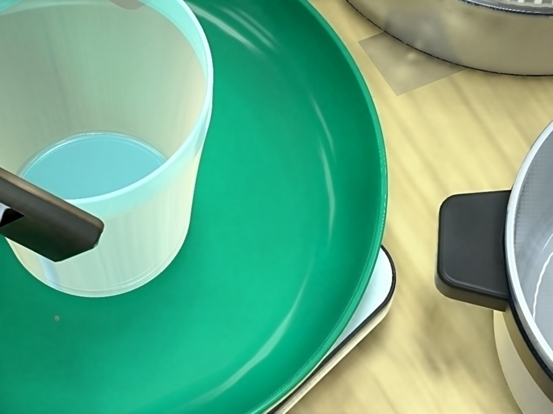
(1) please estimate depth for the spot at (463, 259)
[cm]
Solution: 59.1 centimeters
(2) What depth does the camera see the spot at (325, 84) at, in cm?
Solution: 63.6 centimeters
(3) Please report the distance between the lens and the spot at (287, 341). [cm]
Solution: 60.4 centimeters
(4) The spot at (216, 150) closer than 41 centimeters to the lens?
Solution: no
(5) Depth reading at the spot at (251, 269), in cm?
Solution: 61.6 centimeters
